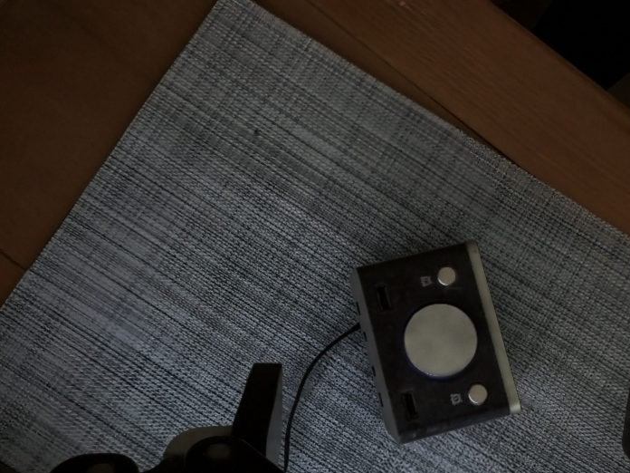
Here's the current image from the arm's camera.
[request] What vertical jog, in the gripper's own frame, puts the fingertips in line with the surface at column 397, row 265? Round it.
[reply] 2 cm down
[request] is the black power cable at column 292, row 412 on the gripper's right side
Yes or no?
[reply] no
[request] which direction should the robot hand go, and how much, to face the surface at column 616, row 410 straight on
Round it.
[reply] 15 cm to the right, 12 cm down
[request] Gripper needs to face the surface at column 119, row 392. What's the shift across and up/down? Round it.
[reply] 17 cm to the left, 11 cm down
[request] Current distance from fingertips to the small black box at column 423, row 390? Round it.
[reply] ~17 cm
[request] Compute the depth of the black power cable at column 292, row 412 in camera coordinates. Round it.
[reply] ~39 cm
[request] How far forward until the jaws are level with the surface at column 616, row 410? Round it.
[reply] ~21 cm
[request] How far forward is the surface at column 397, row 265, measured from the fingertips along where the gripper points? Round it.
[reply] ~18 cm
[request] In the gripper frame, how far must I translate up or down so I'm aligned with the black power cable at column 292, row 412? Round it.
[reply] 11 cm down
